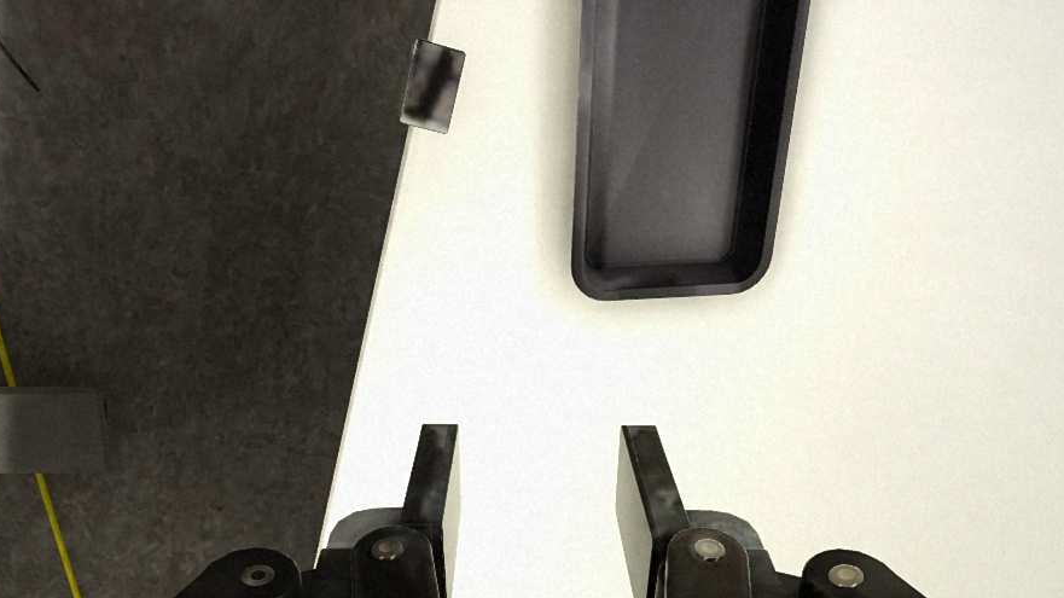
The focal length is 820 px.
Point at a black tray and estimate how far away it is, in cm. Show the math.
Position in the image: (726, 121)
Opposite edges: (576, 145), (787, 153)
Span in the image = √((787 - 576)² + (153 - 145)²) = 211 px
Physical span ≈ 11.9 cm
Distance from the camera = focal length × physical span / span in the image = 820 × 11.9 / 211 = 46.2 cm
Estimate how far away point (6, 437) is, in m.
1.190
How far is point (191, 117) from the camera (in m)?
1.138
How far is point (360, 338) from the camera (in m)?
1.317
